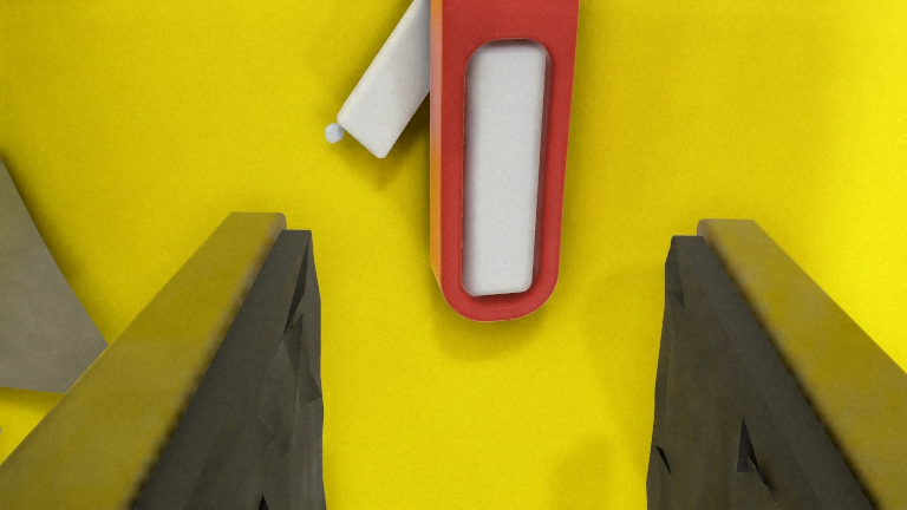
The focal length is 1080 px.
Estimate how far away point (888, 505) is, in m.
0.041
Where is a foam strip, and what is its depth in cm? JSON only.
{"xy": [400, 61], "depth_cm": 10.1}
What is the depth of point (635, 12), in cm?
10.4
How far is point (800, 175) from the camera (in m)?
0.109
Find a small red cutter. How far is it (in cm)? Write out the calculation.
Position in the image: (477, 84)
Opposite edges: (430, 159), (566, 161)
Span in the image = √((566 − 430)² + (161 − 159)²) = 136 px
Real span ≈ 1.3 cm
Depth = focal length × real span / span in the image = 1080 × 1.3 / 136 = 10.3 cm
